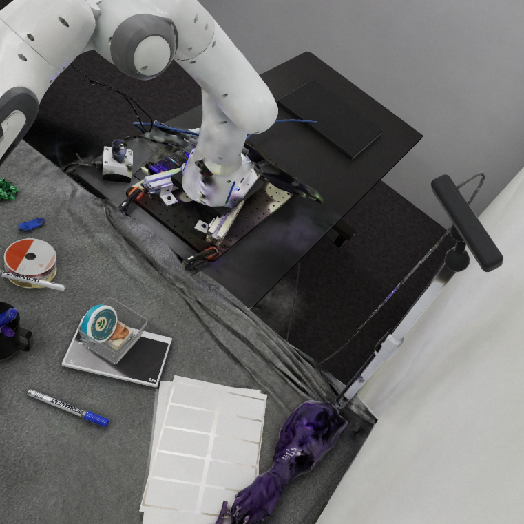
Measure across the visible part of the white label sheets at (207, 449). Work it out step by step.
Real size ≈ 27.9 cm
Edges: (192, 521), (221, 385)
Size in the image = √((221 − 192)² + (521 − 385)²) = 139 px
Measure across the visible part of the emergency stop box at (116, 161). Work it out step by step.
Real size ≈ 10.4 cm
Edges: (92, 161), (132, 161)
Size in the image = 132 − 92 = 40 px
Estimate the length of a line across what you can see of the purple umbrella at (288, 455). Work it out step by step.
Real size ≈ 30.9 cm
Edges: (231, 519), (334, 406)
Size in the image = √((334 − 231)² + (519 − 406)²) = 153 px
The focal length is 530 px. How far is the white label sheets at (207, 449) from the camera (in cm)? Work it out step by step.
Distance from the camera = focal length × real size / size in the image = 530 × 27.9 / 139 = 106.4 cm
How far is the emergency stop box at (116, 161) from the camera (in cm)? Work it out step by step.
Distance from the camera = focal length × real size / size in the image = 530 × 10.4 / 40 = 137.8 cm
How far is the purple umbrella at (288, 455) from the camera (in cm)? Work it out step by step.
Distance from the camera = focal length × real size / size in the image = 530 × 30.9 / 153 = 107.0 cm
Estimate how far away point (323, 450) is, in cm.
113.9
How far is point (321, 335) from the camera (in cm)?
225.8
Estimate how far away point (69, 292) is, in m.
1.188
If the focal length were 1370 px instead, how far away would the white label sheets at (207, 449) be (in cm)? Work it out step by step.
Distance from the camera = focal length × real size / size in the image = 1370 × 27.9 / 139 = 275.0 cm
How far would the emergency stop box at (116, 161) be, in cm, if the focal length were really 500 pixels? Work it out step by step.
Distance from the camera = focal length × real size / size in the image = 500 × 10.4 / 40 = 130.0 cm
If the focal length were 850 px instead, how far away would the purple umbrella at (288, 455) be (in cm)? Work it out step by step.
Distance from the camera = focal length × real size / size in the image = 850 × 30.9 / 153 = 171.7 cm
